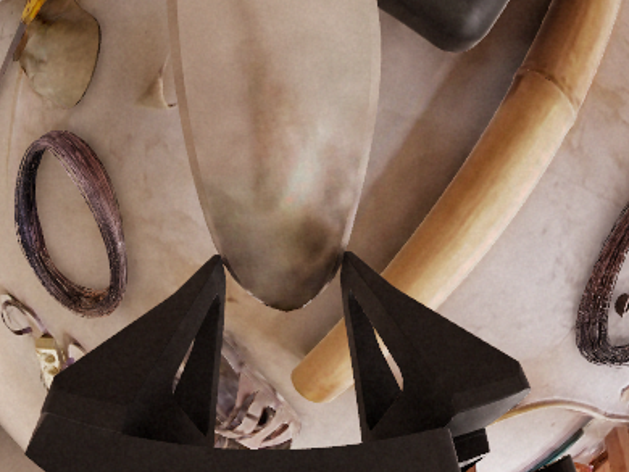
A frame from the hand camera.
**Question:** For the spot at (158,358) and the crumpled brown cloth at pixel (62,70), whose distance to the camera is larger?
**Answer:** the crumpled brown cloth at pixel (62,70)

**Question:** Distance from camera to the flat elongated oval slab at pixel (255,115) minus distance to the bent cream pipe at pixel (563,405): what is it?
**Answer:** approximately -24.2cm

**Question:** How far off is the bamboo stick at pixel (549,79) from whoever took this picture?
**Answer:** approximately 17.6cm

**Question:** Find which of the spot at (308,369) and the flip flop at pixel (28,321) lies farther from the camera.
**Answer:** the flip flop at pixel (28,321)

